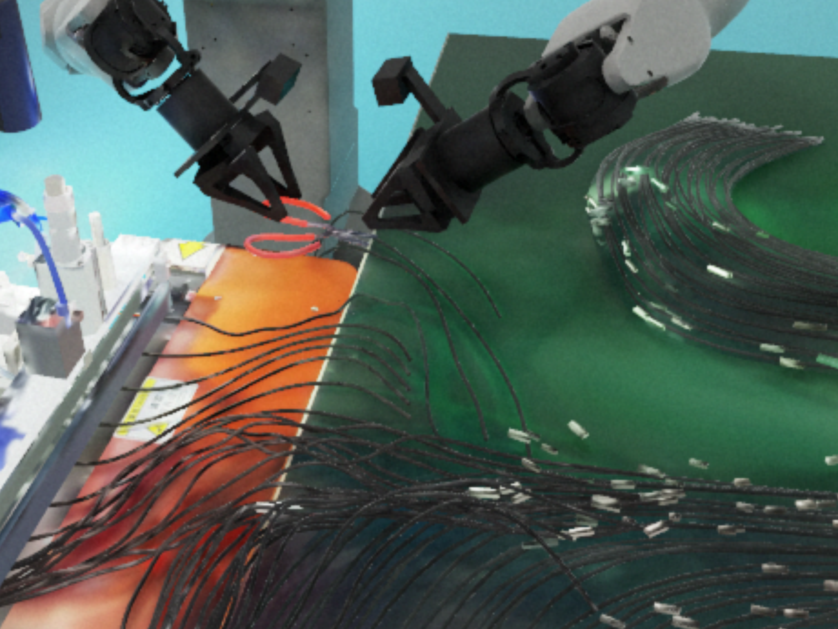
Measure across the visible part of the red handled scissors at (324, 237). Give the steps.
Real size ≈ 11.7 cm
Endpoints: (249, 237), (377, 237)
Size in pixels = 377 - 249 = 128 px
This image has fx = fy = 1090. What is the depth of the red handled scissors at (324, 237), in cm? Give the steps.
Depth = focal length * real size / size in pixels = 1090 * 11.7 / 128 = 99.6 cm
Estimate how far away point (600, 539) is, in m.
0.80
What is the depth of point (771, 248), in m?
1.06
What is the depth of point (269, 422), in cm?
90.5
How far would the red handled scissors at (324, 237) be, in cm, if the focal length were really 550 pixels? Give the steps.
Depth = focal length * real size / size in pixels = 550 * 11.7 / 128 = 50.3 cm
